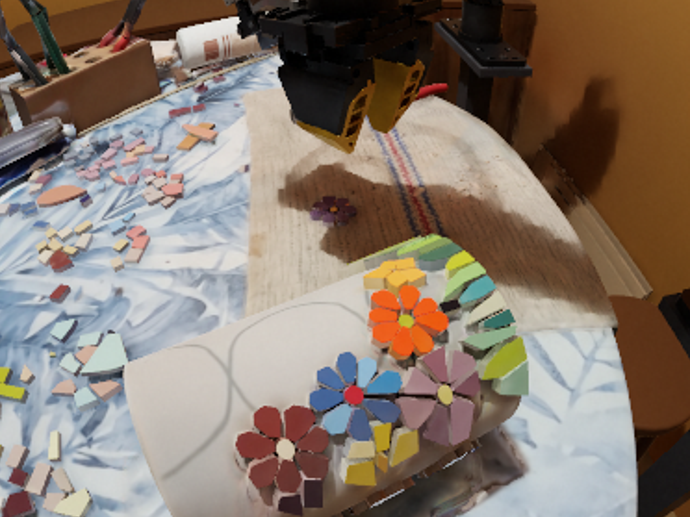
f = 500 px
How much distance separates the camera from the mosaic covered cylinder at pixel (310, 453), in centimeters? 17.4 cm.
In terms of distance from the camera, does the point at (674, 71) exceed the point at (622, 206)? No.
Camera-to-point at (590, 134) range, in centimeters? 116.5 cm.
How far away does the point at (614, 171) sit from the point where this was shot, in centimeters? 108.7 cm.
Where along the depth axis is the point at (366, 479), counting from the camera, in centimeters? 18.1 cm.
